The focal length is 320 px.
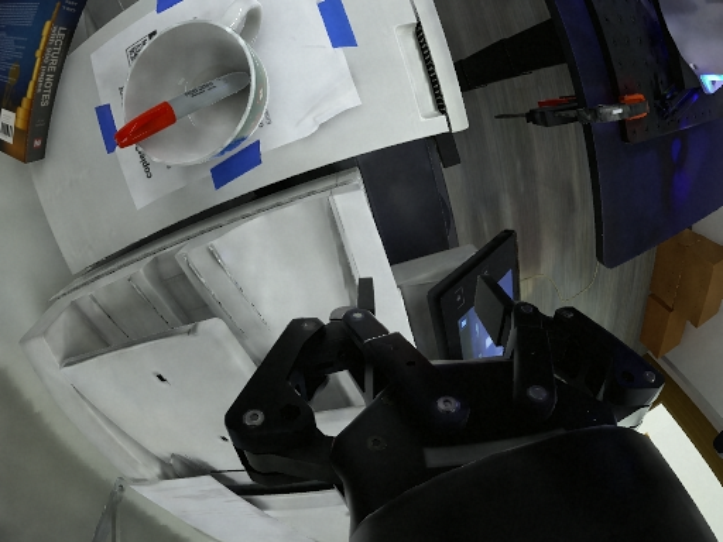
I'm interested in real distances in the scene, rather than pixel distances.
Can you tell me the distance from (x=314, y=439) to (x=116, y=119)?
0.393 meters

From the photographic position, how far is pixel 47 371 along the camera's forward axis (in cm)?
24.4

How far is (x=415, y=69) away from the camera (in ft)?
0.943

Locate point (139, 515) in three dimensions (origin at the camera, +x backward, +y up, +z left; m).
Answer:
(-0.423, -0.518, 0.470)

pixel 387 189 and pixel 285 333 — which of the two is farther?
pixel 387 189

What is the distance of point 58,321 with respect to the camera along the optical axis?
0.254 meters

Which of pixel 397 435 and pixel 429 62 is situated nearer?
pixel 397 435

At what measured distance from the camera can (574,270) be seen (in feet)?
4.994

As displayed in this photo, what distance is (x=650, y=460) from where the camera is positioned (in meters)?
0.030

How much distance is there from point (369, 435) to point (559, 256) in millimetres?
1758

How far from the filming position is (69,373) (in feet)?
0.778

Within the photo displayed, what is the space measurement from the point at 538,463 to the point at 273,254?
29.7cm

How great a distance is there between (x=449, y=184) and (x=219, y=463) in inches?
50.49

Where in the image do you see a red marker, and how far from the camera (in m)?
(188, 107), 0.216 m

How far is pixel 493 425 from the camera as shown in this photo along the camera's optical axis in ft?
0.235

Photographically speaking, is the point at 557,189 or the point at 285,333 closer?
the point at 285,333

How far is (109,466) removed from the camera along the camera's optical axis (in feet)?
1.381

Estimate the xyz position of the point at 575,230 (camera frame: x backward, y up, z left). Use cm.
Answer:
(-142.2, 21.0, -111.9)
